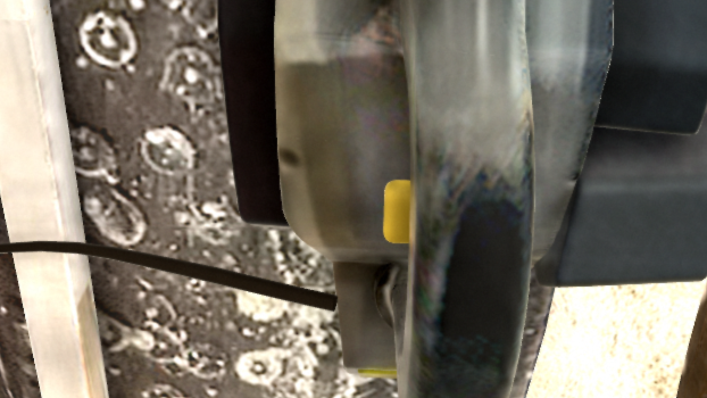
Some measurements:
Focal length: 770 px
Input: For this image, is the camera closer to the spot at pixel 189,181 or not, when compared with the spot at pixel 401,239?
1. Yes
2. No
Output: 2
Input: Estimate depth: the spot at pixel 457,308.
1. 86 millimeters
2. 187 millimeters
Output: 2
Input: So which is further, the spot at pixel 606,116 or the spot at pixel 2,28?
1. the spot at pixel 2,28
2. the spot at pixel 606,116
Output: 1
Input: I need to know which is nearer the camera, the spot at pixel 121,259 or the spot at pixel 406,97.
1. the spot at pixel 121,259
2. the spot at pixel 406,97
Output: 2
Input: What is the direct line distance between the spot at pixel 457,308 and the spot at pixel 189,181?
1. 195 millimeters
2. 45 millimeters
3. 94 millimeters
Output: 1
